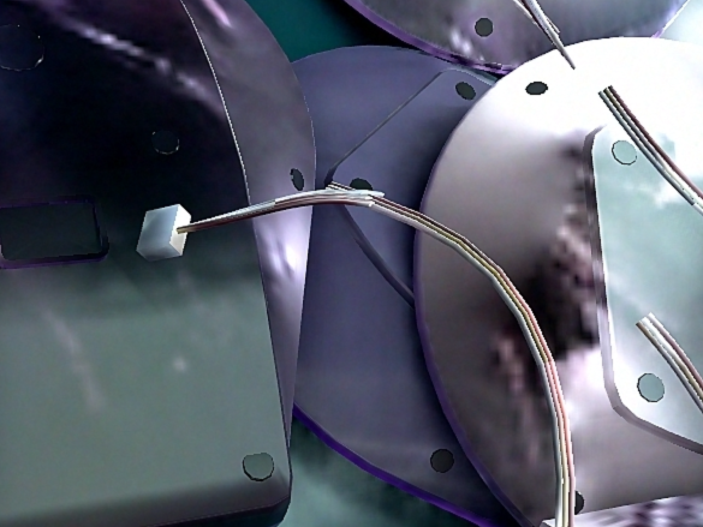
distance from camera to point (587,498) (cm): 18.2
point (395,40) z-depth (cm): 26.0
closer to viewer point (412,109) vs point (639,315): point (639,315)
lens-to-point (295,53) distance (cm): 24.1
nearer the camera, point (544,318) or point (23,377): point (23,377)
